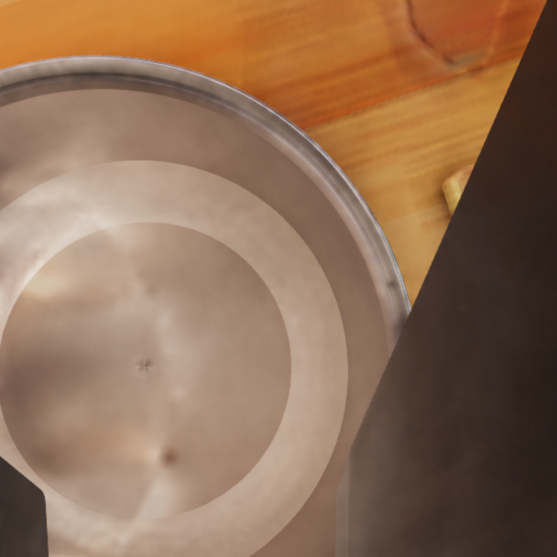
How far is the spot at pixel (32, 213) from where the picture was taken?
=> Depth: 5.7 inches.
From where this photo was taken, how far away is the spot at pixel (60, 274)?
=> About 5.8 inches.
Camera-to-spot at pixel (181, 195) range?
=> Approximately 5.8 inches.
